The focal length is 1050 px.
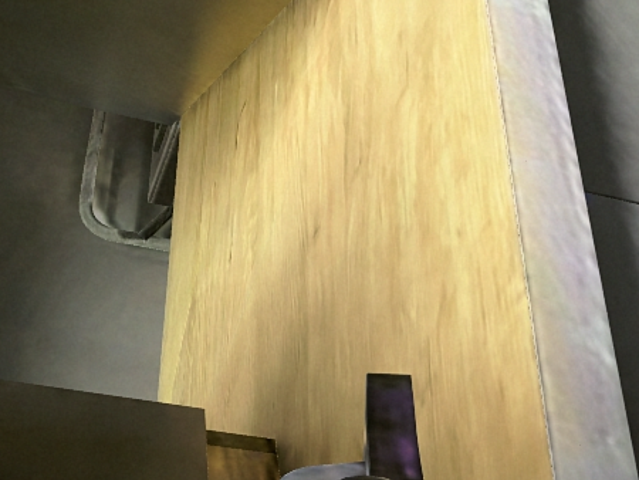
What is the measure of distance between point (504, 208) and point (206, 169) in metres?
0.618

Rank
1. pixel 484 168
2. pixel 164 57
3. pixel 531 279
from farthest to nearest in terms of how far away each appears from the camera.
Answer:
pixel 164 57 → pixel 484 168 → pixel 531 279

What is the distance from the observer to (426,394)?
15.43 inches

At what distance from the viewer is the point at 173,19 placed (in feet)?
2.703

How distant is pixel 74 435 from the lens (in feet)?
1.658

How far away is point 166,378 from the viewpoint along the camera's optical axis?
950 millimetres

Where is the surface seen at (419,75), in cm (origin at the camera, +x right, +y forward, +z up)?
(4.4, 46.4, 7.2)

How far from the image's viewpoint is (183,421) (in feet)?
1.760

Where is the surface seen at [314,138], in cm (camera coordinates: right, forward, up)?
(-0.3, 61.4, 5.9)

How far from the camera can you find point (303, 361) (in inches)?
21.73

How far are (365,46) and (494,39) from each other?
160mm

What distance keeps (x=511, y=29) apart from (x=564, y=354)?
5.58 inches

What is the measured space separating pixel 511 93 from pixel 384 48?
147 mm

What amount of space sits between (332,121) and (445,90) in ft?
0.517

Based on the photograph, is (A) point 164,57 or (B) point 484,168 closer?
(B) point 484,168

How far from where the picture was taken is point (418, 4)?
19.05 inches

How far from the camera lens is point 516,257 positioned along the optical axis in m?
0.344

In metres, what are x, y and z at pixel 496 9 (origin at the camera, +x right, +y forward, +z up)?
(0.068, 0.409, 0.089)

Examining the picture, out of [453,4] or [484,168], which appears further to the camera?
[453,4]

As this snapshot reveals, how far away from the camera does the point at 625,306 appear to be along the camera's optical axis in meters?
0.373

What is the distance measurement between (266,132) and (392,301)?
12.69 inches

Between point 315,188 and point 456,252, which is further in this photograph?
point 315,188

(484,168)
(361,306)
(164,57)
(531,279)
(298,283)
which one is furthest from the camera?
(164,57)
